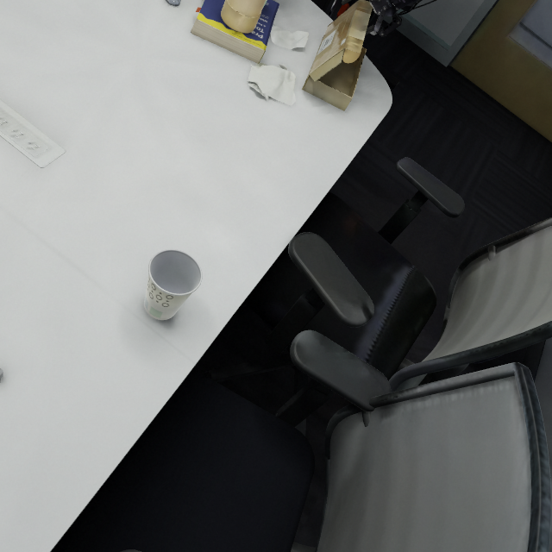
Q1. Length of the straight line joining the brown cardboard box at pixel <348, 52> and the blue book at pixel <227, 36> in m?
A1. 0.31 m

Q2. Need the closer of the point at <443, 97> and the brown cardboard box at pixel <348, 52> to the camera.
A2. the brown cardboard box at pixel <348, 52>

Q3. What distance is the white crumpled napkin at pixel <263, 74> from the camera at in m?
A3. 1.47 m

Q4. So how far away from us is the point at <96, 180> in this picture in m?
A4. 1.11 m

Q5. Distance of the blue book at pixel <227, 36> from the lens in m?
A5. 1.45 m

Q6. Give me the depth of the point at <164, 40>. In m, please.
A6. 1.41 m

